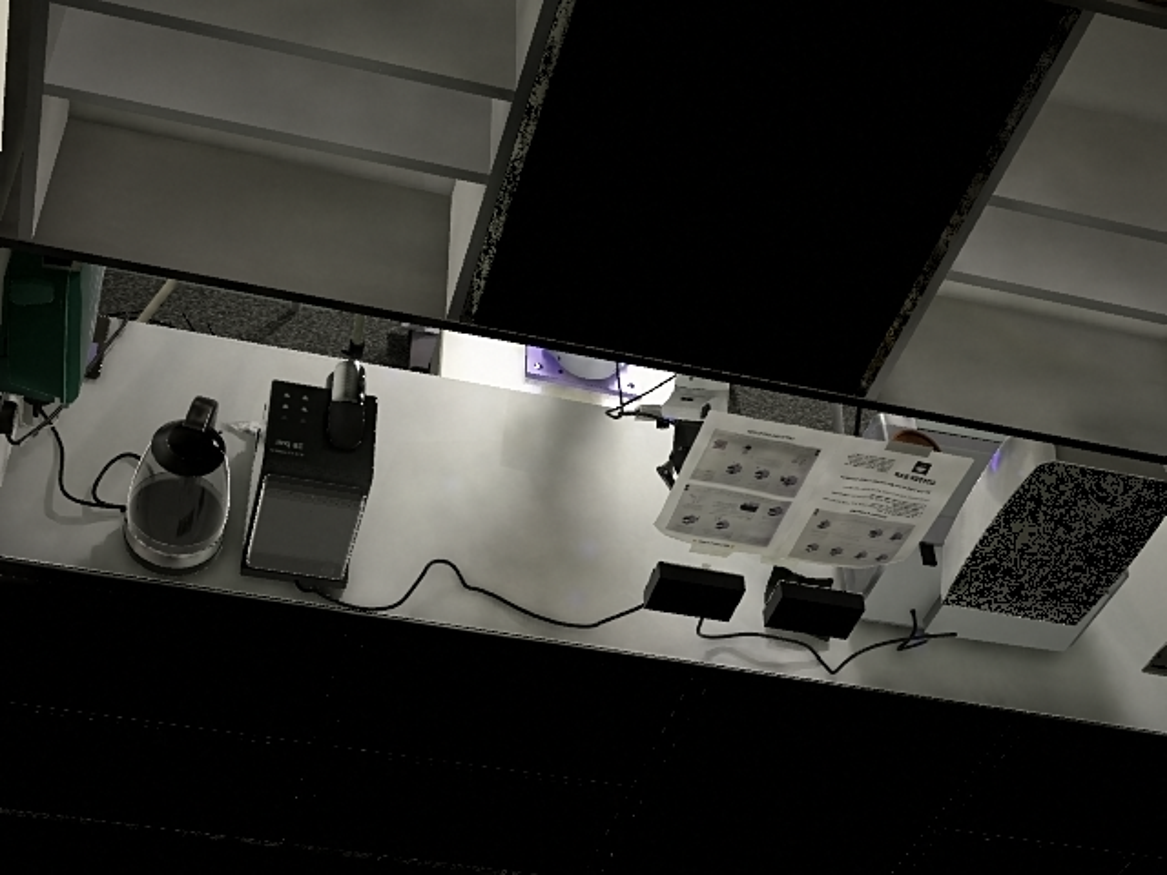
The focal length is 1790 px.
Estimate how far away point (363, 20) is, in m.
2.196
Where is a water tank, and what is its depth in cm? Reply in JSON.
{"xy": [310, 522], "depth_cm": 282.6}
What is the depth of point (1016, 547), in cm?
285.0
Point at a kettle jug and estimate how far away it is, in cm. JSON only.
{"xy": [175, 509], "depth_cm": 277.5}
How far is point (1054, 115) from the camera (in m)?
2.492
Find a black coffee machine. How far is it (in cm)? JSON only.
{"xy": [312, 418], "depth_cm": 286.9}
